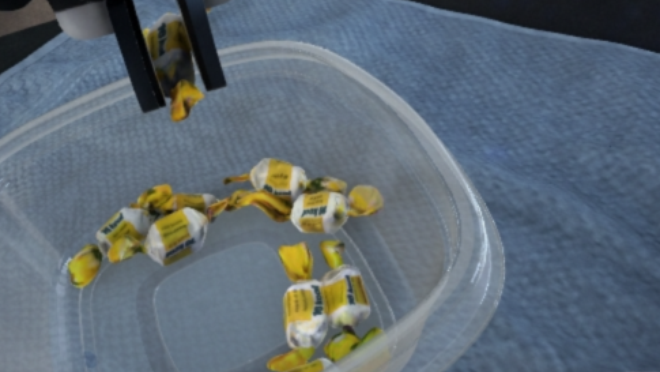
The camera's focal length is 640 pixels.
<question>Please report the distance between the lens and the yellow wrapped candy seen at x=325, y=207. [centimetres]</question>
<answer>around 25.6 cm</answer>
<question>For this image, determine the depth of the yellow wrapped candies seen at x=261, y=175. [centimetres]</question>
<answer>around 27.8 cm</answer>
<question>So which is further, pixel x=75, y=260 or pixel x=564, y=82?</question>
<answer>pixel x=564, y=82</answer>
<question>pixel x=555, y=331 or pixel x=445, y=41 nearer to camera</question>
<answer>pixel x=555, y=331</answer>
